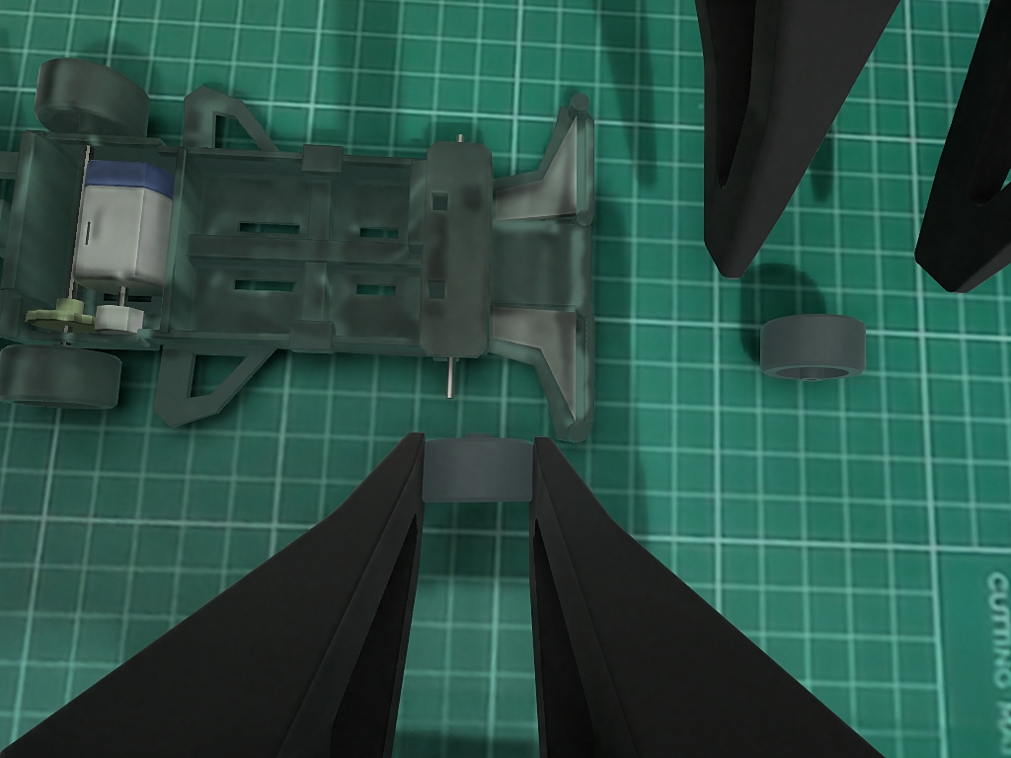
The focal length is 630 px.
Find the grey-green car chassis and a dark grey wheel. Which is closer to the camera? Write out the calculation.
Grey-green car chassis: at (515, 280), depth ≈ 14.6 cm
Dark grey wheel: at (461, 476), depth ≈ 10.7 cm
Comparison: 10.7 < 14.6
Answer: dark grey wheel
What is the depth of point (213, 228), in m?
0.146
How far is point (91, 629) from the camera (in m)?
0.136
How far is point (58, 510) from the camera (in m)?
0.139
